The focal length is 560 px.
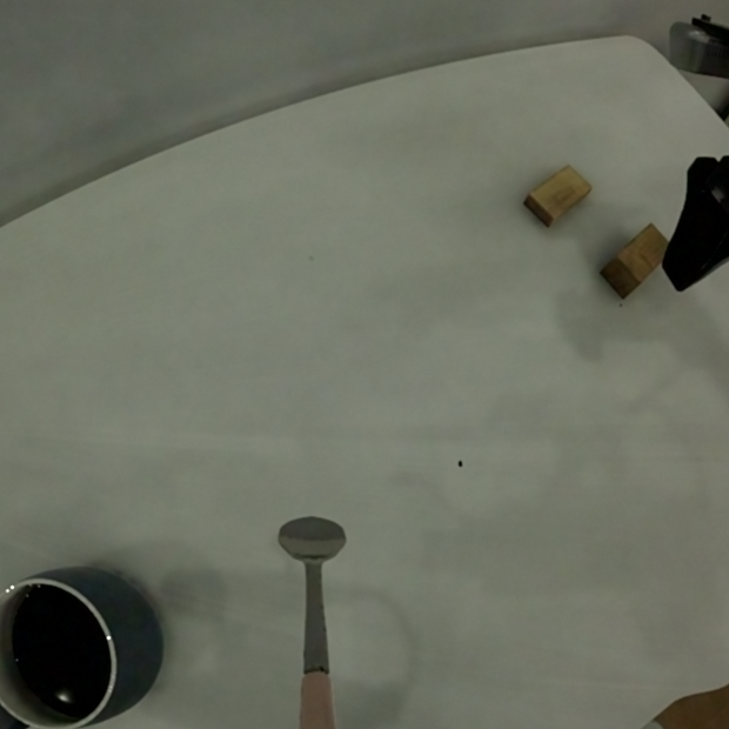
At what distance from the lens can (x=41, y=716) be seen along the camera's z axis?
21.4cm

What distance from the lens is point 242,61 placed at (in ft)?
1.328

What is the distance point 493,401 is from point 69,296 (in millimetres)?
314

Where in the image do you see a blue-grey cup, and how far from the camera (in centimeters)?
(88, 657), 24.9 centimeters

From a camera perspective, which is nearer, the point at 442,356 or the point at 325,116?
the point at 442,356

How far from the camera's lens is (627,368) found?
39.8cm

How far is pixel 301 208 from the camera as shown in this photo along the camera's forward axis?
1.360ft

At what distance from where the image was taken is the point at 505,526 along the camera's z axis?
0.347 metres

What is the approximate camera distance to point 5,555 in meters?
0.301

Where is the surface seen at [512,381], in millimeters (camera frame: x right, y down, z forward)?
(104, 11, 383)

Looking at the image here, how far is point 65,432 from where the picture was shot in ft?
1.101

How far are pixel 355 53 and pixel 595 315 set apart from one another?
1.015ft

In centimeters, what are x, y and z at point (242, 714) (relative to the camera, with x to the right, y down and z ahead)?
(-7.1, 21.3, 28.7)

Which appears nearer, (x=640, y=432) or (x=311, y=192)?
(x=640, y=432)

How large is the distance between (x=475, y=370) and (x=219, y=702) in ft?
0.904

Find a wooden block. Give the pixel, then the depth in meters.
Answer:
(539, 201), 0.424 meters

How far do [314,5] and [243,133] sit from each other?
0.125m

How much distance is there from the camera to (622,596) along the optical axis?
337 mm

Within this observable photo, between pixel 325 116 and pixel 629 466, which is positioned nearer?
pixel 629 466
